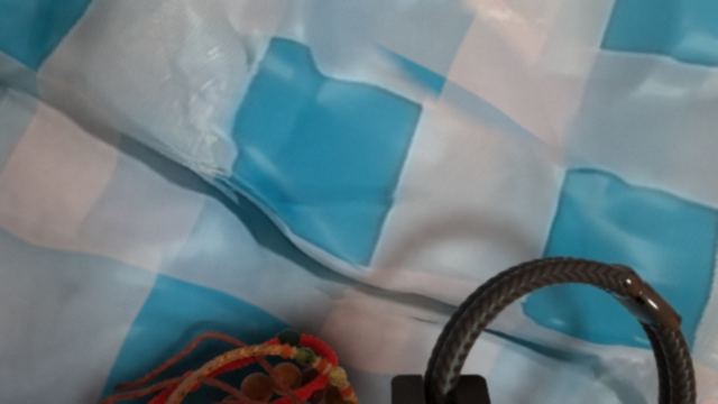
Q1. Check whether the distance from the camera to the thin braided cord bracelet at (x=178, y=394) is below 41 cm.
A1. yep

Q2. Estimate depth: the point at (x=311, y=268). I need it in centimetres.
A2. 21.0 cm

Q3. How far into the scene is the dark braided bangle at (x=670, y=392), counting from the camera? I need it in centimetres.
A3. 17.9 cm

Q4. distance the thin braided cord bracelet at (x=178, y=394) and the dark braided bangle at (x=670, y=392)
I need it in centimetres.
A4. 13.8 cm

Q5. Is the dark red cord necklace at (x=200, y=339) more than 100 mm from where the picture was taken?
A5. yep

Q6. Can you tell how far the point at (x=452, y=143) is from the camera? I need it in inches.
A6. 8.6 in

